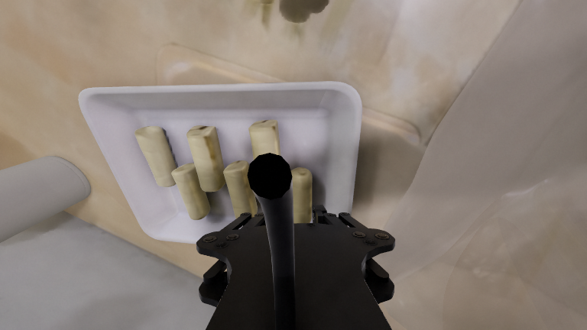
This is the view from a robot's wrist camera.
Closer to the TCP: the white spray bottle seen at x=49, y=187 or the pale dough roll seen at x=160, y=166?

the pale dough roll

If the hand keeps moving straight where it points, how far until the fingertips are level with the surface at x=189, y=259?

13.0 centimeters

Distance between end-effector fingertips and the dough roll seen at x=200, y=205?

11.7 centimeters

